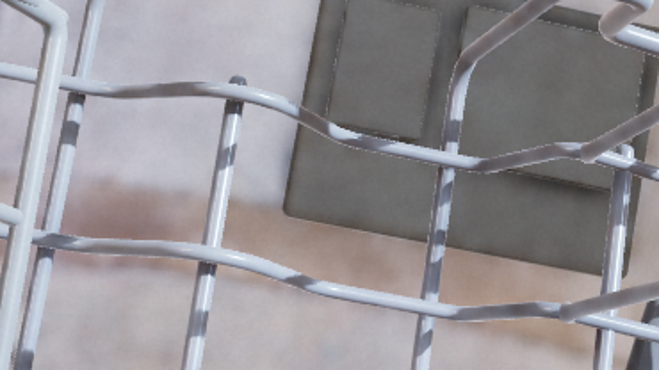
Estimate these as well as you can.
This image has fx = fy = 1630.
what depth is the spot at pixel x=538, y=310 at
Use cm.
Answer:
31.0 cm.
From this vantage point, how far off is the spot at pixel x=100, y=148 in cm?
Answer:
64.8 cm.
What is the depth value of the spot at pixel x=104, y=176 in cm?
Answer:
64.8 cm.
